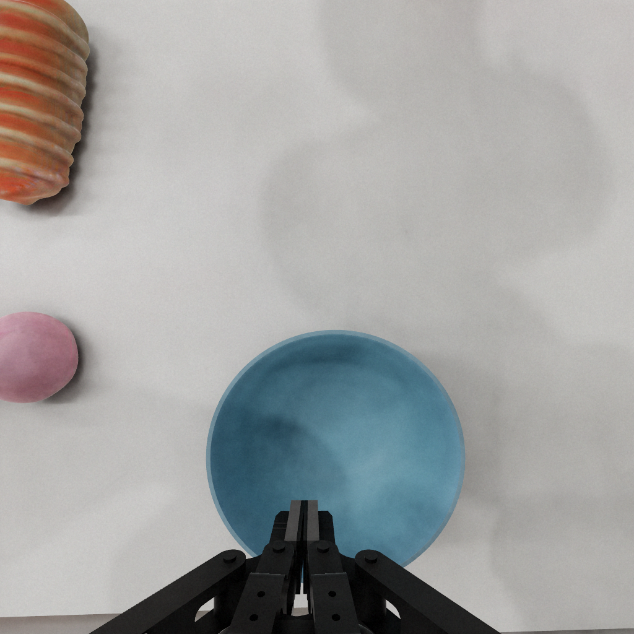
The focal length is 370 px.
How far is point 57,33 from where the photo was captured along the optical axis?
0.256 meters

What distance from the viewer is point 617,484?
11.39 inches

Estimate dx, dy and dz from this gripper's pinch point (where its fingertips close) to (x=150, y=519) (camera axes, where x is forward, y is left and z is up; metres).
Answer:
(0.109, 0.125, -0.056)

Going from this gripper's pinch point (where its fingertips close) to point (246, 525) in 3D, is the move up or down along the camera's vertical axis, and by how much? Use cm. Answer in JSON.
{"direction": "down", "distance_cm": 2.5}

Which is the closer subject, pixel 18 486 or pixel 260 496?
pixel 260 496

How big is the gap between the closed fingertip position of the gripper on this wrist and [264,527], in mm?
68

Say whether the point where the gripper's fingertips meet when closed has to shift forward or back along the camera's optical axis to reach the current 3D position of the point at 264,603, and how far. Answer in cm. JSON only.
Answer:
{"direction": "back", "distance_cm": 7.1}

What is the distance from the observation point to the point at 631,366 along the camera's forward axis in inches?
11.38

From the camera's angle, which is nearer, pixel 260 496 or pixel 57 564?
pixel 260 496

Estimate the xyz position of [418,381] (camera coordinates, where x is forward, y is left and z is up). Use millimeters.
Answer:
(237, -65, -41)

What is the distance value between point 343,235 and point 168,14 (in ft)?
0.727

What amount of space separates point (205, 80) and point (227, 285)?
0.163 metres

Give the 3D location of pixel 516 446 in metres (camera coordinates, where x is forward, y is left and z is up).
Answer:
(0.290, -0.156, -0.102)

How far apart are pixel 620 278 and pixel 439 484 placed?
0.218 metres

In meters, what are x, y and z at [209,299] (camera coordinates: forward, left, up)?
(0.290, 0.085, 0.014)

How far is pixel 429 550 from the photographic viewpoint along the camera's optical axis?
0.290 meters

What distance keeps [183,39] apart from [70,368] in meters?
0.269

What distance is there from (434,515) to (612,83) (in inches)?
13.74

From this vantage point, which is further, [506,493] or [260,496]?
[506,493]

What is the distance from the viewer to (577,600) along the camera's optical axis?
0.950 ft

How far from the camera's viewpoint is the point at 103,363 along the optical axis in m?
0.291

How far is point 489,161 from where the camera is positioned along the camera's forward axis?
0.948 ft

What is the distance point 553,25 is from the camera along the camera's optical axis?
11.36 inches

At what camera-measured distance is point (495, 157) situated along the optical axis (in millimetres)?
289

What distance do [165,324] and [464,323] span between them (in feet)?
0.772
